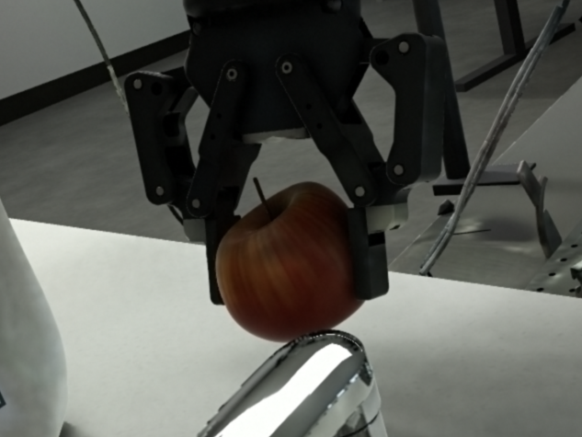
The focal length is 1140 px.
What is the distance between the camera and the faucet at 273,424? 217 mm
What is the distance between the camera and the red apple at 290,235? 447 mm
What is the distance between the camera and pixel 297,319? 450 mm
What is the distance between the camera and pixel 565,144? 1178 mm
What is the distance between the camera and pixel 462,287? 602 mm
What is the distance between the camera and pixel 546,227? 933 mm
